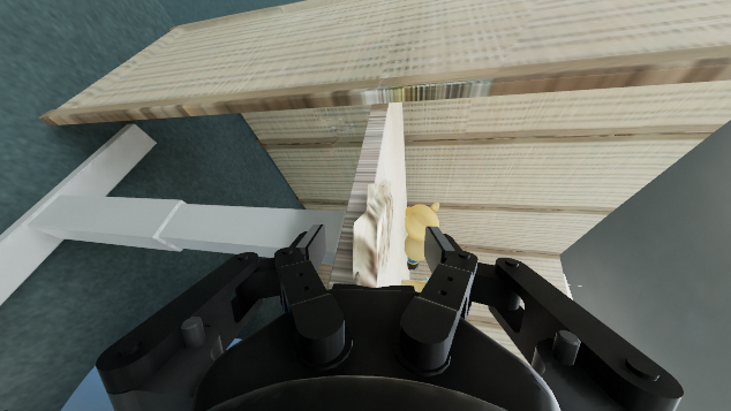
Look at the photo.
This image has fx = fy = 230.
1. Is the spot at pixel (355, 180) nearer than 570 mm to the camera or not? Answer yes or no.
yes
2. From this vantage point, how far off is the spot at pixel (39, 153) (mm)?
488
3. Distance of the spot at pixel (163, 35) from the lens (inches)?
28.0
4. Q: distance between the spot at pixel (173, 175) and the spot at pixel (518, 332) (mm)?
978
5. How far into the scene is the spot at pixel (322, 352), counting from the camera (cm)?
5.4
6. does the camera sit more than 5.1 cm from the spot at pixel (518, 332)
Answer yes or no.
yes
